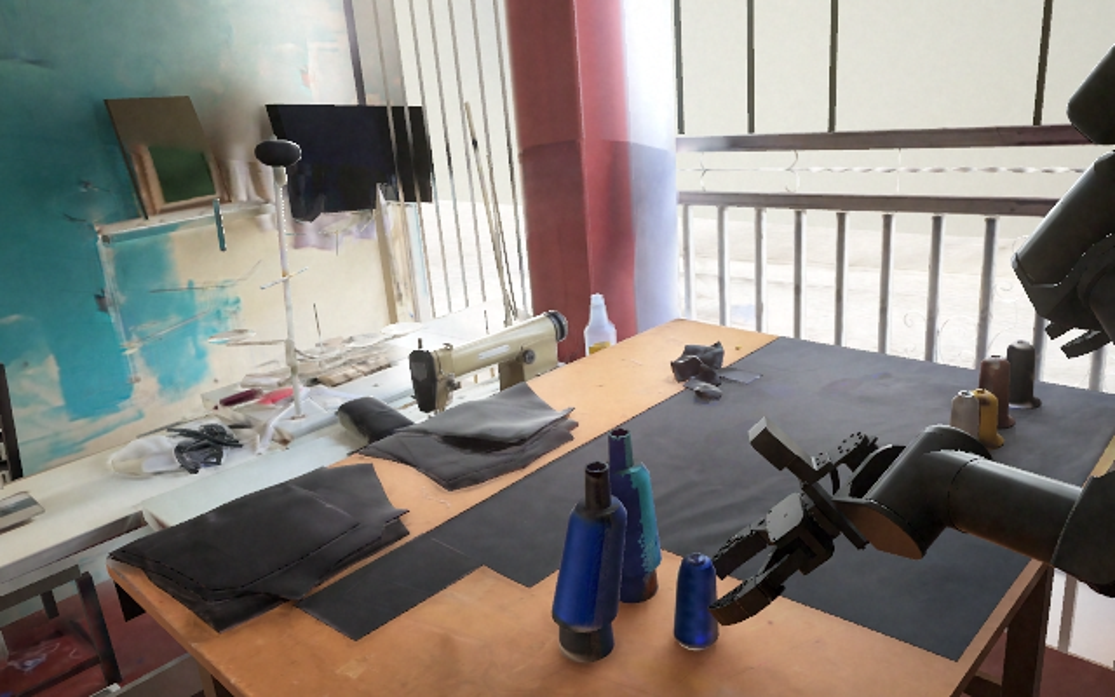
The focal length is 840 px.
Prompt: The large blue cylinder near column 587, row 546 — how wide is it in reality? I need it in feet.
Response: ~0.2 feet

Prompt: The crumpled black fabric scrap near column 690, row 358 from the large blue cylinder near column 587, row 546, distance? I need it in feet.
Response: ~3.3 feet

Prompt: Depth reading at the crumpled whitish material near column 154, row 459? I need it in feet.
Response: ~6.8 feet

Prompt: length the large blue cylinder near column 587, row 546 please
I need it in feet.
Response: ~0.8 feet

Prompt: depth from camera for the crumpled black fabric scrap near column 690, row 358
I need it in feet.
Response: ~6.2 feet

